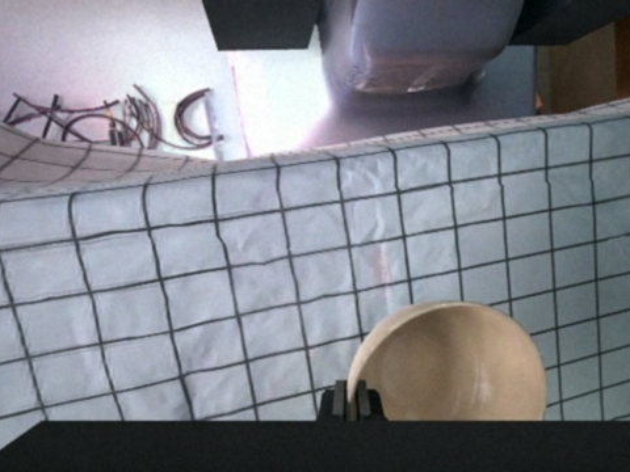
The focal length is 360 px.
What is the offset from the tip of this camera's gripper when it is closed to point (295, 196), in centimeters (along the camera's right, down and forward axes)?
(-3.4, -12.2, 8.2)

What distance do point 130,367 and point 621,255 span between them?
0.440 m

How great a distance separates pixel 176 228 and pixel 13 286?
111 mm

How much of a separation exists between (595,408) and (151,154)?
1.759 ft

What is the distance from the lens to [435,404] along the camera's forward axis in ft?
0.777

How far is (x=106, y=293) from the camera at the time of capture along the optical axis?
0.884 ft

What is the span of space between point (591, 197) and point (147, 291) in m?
0.386

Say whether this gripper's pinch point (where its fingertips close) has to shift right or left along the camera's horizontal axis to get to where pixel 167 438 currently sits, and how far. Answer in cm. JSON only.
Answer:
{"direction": "left", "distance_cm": 3.9}

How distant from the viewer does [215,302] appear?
0.918 ft

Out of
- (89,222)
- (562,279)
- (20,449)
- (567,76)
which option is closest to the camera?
(20,449)

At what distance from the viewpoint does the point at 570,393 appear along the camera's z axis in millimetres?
334

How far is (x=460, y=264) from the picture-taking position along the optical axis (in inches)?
11.94

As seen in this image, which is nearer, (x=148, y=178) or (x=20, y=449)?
(x=20, y=449)

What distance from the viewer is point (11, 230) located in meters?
0.258

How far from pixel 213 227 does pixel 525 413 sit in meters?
0.238

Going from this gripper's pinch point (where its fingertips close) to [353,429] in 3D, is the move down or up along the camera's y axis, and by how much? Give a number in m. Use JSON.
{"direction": "up", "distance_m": 0.066}

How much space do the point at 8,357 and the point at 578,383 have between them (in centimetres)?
47.8

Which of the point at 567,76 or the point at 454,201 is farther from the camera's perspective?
the point at 567,76

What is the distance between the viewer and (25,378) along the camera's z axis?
269 mm

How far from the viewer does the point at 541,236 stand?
0.311 metres

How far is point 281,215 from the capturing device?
27.9 cm

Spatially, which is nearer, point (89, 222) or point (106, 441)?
point (106, 441)

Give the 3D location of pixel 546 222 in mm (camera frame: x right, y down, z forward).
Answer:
(211, -13, 311)

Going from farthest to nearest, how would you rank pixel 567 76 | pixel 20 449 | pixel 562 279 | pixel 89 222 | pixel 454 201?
pixel 567 76
pixel 562 279
pixel 454 201
pixel 89 222
pixel 20 449

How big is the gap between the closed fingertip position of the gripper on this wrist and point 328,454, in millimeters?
168

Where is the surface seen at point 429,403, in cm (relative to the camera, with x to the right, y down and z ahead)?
(7.8, 11.3, 23.7)

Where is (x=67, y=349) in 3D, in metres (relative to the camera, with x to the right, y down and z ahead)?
(-0.173, 0.080, 0.270)
